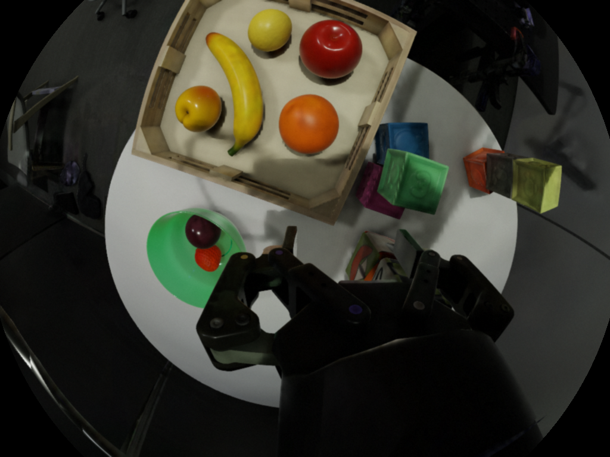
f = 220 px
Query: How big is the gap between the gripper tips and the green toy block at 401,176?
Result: Distance is 0.081 m.
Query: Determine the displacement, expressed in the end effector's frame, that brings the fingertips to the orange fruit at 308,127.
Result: In the tool frame, the offset from the fingertips to the orange fruit at 308,127 is 0.031 m to the left, 0.082 m up and 0.074 m forward.
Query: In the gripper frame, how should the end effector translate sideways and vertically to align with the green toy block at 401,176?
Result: To line the gripper up with the green toy block at 401,176 in its own frame, it should move 0.058 m to the right and 0.041 m up.
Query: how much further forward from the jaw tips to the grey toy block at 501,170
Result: About 0.067 m.
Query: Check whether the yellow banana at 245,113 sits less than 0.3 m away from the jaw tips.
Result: Yes.
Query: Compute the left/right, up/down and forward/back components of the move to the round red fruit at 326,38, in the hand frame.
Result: 0.012 m to the left, 0.185 m up and 0.076 m forward to get there.
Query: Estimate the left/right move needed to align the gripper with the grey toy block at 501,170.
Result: Looks like 0.230 m to the right.
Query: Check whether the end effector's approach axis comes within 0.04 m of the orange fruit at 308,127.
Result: No.
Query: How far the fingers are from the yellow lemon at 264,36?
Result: 0.237 m in a straight line.
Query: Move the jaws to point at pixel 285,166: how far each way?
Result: Translate 0.062 m to the left and 0.032 m up.
